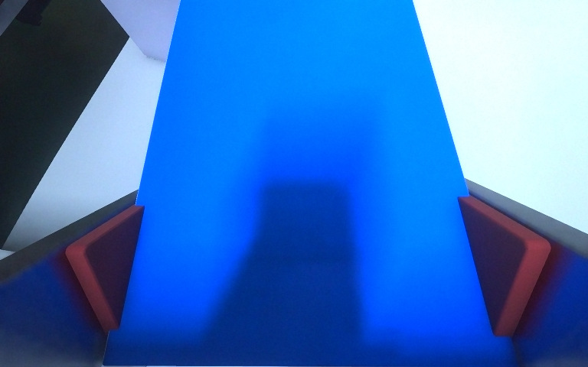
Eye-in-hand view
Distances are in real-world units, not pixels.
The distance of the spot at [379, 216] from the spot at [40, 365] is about 6 cm.
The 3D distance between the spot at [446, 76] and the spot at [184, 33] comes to 24 cm.
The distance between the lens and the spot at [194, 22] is 7 cm.
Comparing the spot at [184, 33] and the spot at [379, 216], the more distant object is the spot at [184, 33].
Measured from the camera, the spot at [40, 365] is 3 cm away.
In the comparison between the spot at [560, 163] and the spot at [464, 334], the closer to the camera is the spot at [464, 334].
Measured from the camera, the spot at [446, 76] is 21 cm away.
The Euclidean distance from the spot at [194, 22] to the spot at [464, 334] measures 10 cm.
